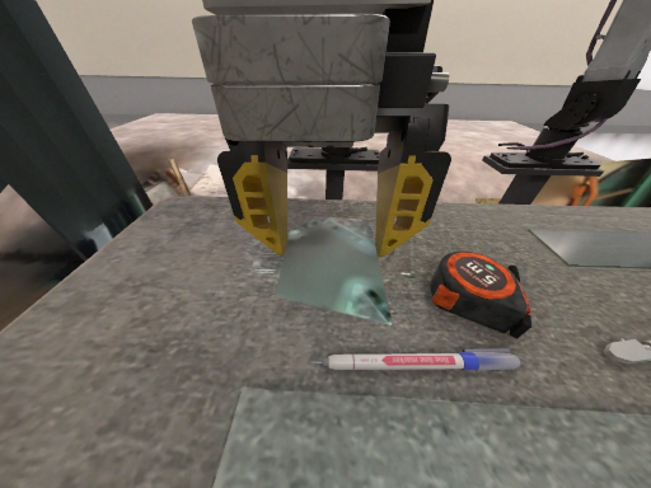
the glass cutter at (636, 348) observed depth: 6.5 in
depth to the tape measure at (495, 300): 6.6 in
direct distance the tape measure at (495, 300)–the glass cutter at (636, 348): 4.4 in
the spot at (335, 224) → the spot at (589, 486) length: 8.0 in
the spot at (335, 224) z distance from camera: 7.1 in
